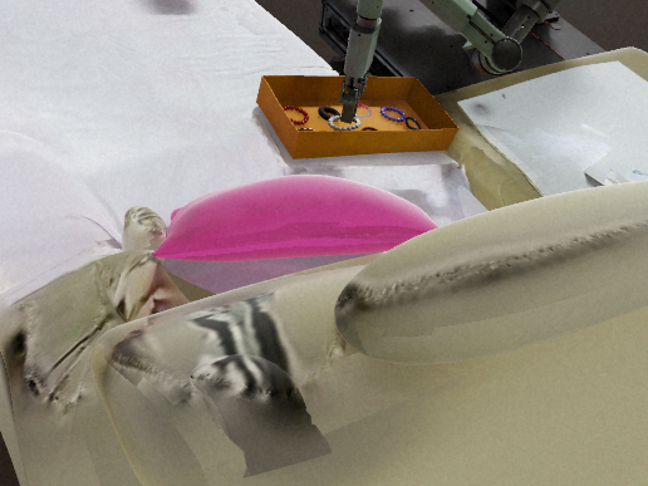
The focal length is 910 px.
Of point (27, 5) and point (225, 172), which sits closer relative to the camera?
point (225, 172)

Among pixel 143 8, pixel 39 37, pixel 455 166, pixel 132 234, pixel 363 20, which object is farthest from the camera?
pixel 143 8

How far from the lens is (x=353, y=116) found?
181.8 cm

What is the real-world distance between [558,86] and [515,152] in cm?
30.2

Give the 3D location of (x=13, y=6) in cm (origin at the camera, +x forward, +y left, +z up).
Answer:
(207.0, 69.6, 53.1)

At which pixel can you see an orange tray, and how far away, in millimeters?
(433, 126), 1926 millimeters

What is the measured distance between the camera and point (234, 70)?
1.975 meters

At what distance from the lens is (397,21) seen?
2.340 meters

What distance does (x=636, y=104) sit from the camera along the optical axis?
6.653 feet

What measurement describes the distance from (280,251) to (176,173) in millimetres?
521

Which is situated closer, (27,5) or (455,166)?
(455,166)

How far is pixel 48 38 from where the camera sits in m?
1.980

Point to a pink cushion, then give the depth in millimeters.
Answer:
(348, 226), 1249 millimeters

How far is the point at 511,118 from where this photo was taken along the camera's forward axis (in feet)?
6.450

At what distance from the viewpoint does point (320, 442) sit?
852 mm

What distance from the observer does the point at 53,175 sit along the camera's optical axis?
156.9cm

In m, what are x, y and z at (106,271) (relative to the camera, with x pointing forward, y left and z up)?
(1.329, 0.311, -0.041)

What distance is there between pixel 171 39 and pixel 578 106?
3.034 feet

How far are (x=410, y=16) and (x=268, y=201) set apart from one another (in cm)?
124.8
